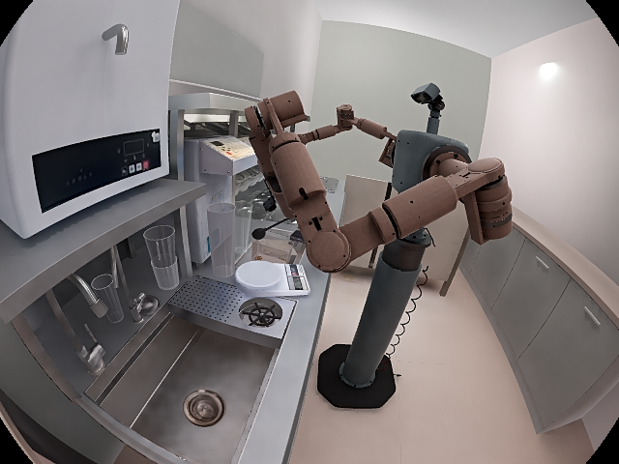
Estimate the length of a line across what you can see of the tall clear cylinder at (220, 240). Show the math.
Real span ≈ 7.8 cm
Opposite edges: (208, 240), (235, 240)
Span in the image = 235 - 208 = 27 px
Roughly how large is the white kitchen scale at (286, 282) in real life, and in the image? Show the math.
Real span ≈ 22.1 cm
Opposite edges: (234, 278), (306, 278)
Span in the image = 306 - 234 = 72 px
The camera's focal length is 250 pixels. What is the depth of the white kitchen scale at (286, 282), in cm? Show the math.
Depth = focal length * real span / span in the image = 250 * 22.1 / 72 = 76.7 cm
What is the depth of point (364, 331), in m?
1.02
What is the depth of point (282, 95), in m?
0.41
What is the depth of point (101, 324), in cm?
45.6
